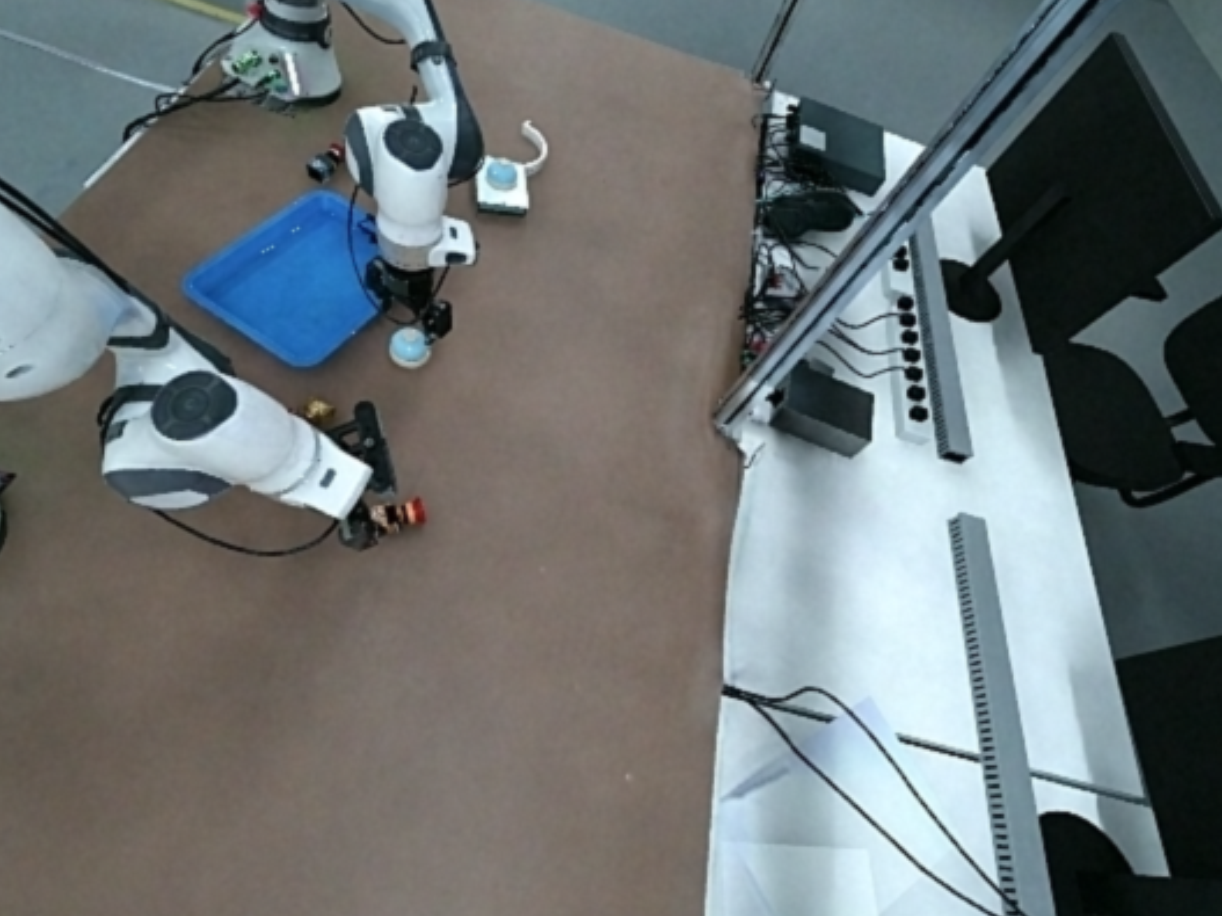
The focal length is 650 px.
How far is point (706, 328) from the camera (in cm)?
127.7
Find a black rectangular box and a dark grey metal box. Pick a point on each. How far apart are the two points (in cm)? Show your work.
Black rectangular box: pixel (828, 144), depth ≈ 164.7 cm
Dark grey metal box: pixel (842, 404), depth ≈ 119.0 cm
Offset across the image ≈ 69.1 cm
Depth offset = 164.7 - 119.0 = 45.7 cm
Total distance = sqrt(offset across the image^2 + depth offset^2) = sqrt(69.1^2 + 45.7^2) = 82.8 cm
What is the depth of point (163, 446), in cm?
57.3
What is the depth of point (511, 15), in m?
1.703
